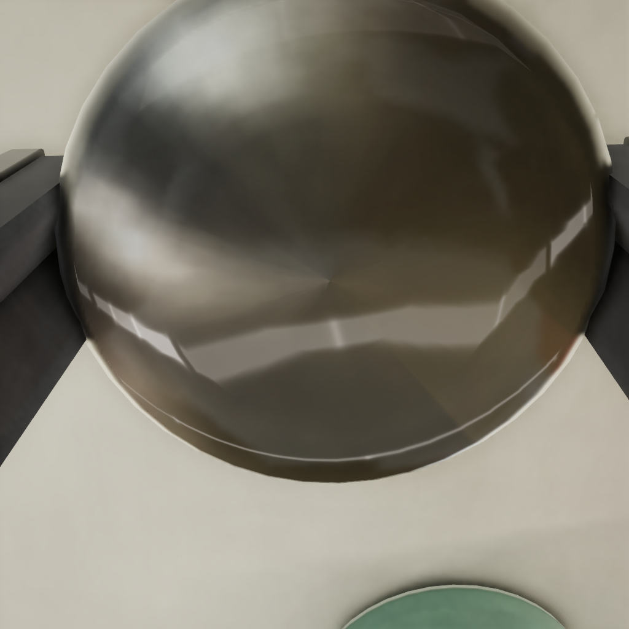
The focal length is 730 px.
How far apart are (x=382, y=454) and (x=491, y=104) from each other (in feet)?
0.152

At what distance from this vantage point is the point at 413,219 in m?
0.082

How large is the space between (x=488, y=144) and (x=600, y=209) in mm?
16

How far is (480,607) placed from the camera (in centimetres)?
16.8

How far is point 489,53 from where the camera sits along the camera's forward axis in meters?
0.076

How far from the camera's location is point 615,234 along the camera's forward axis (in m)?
0.092

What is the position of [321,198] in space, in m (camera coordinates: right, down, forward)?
(0.001, -0.013, 0.082)

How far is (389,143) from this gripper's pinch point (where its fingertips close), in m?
0.033

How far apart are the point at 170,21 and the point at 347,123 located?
0.022 metres

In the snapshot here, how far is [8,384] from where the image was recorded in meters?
0.076

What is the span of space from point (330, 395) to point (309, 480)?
1.4 cm

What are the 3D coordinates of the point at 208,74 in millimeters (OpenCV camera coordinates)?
(-11, -25, 77)

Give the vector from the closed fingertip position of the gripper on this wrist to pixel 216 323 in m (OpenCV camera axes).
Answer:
(-0.015, 0.017, -0.022)

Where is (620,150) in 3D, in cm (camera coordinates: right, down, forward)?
(4.0, -2.1, 9.6)

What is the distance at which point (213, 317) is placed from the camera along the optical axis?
89 mm

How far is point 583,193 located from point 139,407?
0.062 meters

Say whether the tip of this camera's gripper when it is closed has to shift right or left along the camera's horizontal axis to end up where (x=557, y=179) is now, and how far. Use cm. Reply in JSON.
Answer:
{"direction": "right", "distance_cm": 2.4}

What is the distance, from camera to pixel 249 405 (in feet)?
0.309

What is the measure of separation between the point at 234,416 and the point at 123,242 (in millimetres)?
27

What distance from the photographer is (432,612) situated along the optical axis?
16.8 centimetres

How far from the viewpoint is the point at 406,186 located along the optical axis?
0.265ft
